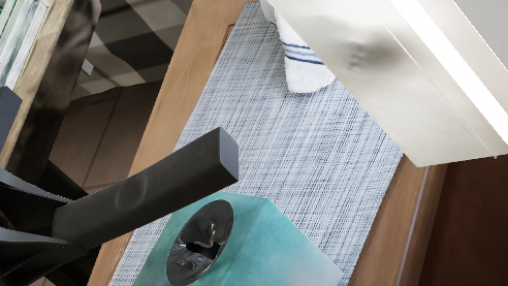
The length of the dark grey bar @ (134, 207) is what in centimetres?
~18 centimetres

